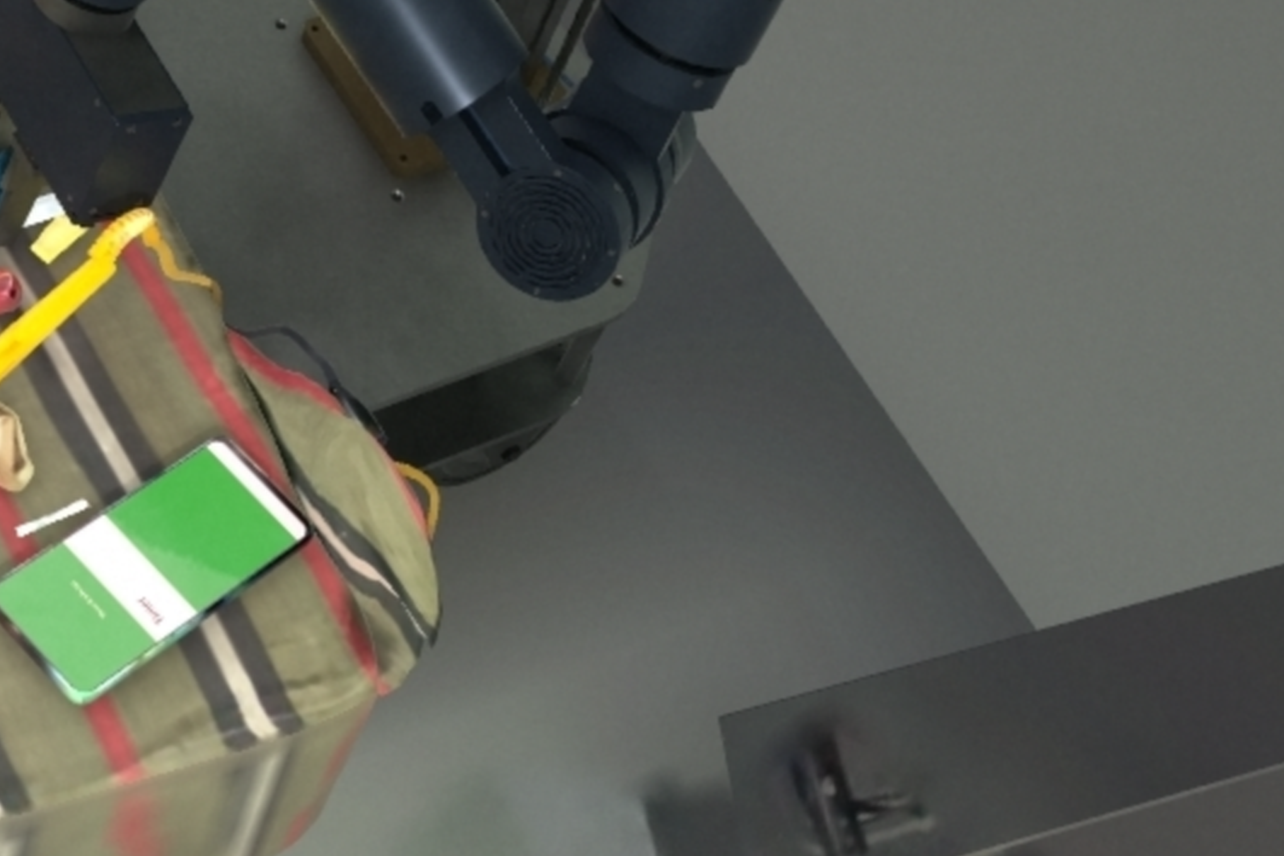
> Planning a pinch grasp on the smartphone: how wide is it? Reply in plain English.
roughly 0.077 m
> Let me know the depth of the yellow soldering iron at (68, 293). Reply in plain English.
Close to 1.013 m.
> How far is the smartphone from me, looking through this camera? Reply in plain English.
About 1.039 m from the camera.
